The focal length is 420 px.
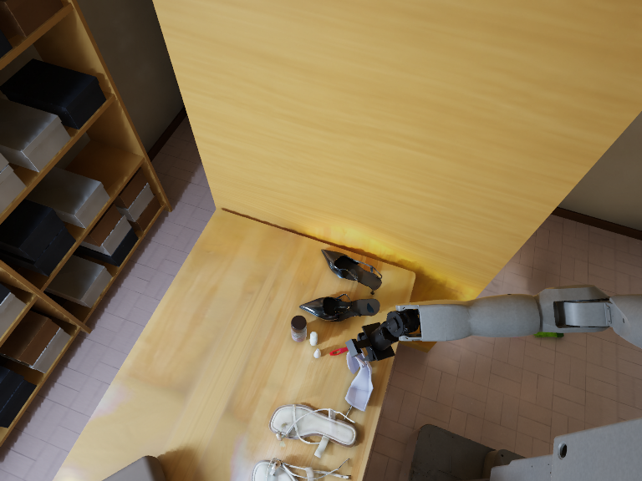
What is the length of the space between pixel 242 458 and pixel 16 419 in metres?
1.297

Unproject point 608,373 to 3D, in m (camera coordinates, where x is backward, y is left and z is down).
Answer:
(-2.137, -1.466, 0.681)

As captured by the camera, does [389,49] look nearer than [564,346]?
Yes

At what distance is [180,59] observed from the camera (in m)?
1.081

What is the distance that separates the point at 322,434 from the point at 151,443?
0.489m

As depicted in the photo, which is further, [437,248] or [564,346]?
[564,346]

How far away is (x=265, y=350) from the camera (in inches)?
53.11

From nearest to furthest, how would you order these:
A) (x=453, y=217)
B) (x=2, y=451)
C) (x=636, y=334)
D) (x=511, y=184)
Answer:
(x=636, y=334)
(x=511, y=184)
(x=453, y=217)
(x=2, y=451)

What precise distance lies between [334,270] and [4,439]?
163.3 centimetres

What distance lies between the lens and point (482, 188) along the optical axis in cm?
108.8

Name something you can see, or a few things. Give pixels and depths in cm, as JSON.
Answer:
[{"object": "black high heel shoe", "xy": [340, 309], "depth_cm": 141.4}, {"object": "white sandal", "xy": [267, 468], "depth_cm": 115.0}]

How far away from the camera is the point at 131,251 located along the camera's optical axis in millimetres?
2282

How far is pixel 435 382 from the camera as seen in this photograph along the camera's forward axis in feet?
6.828

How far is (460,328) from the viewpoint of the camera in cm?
101.8

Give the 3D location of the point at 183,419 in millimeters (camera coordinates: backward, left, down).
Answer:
(-1234, 405, 529)

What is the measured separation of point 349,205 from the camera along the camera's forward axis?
4.410 feet

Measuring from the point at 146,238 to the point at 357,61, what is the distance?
6.322 ft

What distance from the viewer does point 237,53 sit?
1.001m
